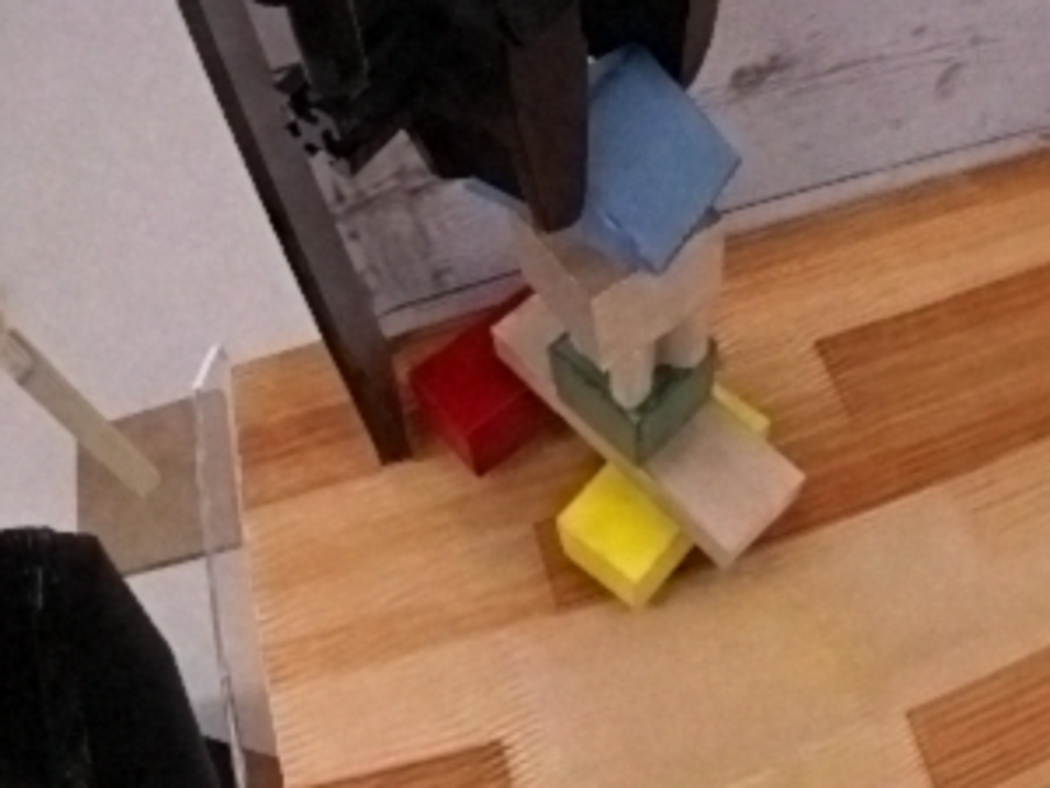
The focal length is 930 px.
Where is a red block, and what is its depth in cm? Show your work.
Position in the image: (491, 432)
Edges: (462, 332), (538, 433)
Size in pixels = √((538 − 462)² + (433 − 332)²) = 126 px
Actual size ≈ 3.9 cm
Depth = focal length × actual size / size in pixels = 930 × 3.9 / 126 = 28.8 cm
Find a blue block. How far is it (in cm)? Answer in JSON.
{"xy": [645, 141], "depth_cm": 14.5}
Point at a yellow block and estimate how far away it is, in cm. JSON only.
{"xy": [603, 527], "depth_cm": 23.6}
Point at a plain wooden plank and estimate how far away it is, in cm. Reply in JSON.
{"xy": [705, 481], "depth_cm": 22.4}
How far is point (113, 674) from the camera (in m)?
0.465
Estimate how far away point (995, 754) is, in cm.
21.1
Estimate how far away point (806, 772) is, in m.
0.220
